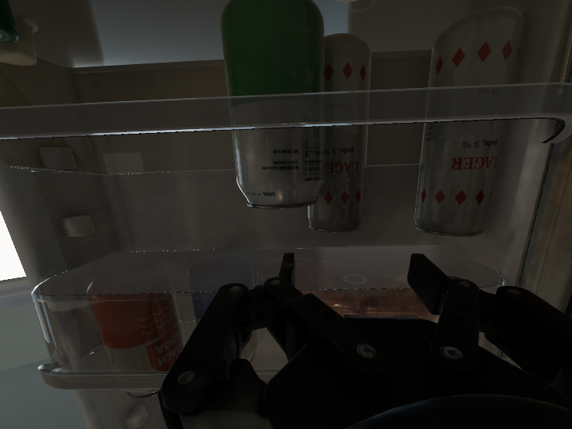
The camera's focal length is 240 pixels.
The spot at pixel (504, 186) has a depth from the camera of 0.184 m.
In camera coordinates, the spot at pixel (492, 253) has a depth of 0.191 m.
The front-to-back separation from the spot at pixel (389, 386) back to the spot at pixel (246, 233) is 0.225 m.
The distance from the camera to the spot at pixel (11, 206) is 0.206 m.
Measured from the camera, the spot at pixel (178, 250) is 0.296 m away.
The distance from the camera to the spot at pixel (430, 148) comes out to 0.197 m.
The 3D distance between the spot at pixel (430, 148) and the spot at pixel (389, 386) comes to 0.191 m.
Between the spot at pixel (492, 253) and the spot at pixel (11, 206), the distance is 0.392 m.
